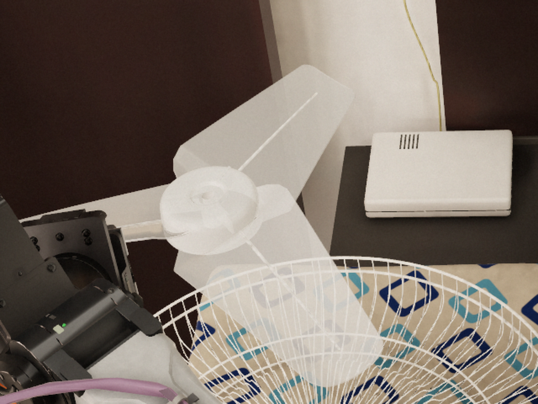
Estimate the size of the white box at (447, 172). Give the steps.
True size ≈ 16.7 cm
Endpoints: (368, 174), (511, 172)
Size in the image = √((511 − 368)² + (174 − 172)²) = 143 px
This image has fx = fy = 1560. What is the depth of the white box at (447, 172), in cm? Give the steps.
Distance from the camera = focal length × true size / size in the image = 1560 × 16.7 / 143 = 182.2 cm
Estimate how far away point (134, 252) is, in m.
1.98
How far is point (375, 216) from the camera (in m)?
1.82
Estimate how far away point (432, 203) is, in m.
1.80
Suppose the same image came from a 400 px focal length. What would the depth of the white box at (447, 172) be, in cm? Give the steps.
Distance from the camera = focal length × true size / size in the image = 400 × 16.7 / 143 = 46.7 cm
